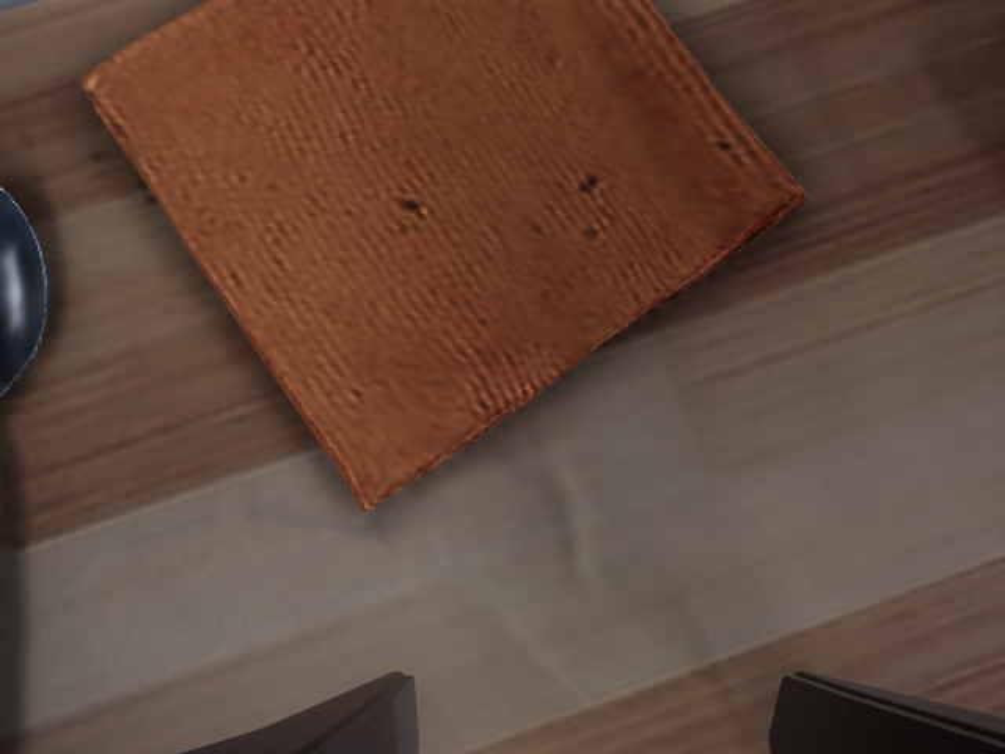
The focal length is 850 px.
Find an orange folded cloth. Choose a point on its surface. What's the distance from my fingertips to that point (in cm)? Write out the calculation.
Where the fingertips would meet: at (595, 705), depth ≈ 9.6 cm
Orange folded cloth: at (421, 263), depth ≈ 15.4 cm
Ahead = object depth - fingertip depth = 15.4 - 9.6 = 5.8 cm
Right of the fingertips ≈ -2.5 cm
Down from the fingertips ≈ -5.8 cm
Total distance = sqrt(ahead^2 + right^2 + down^2) = sqrt(5.8^2 + (-2.5)^2 + (-5.8)^2) = 8.6 cm
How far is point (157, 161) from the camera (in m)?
0.16
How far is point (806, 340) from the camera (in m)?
0.16
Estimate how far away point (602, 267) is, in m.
0.15
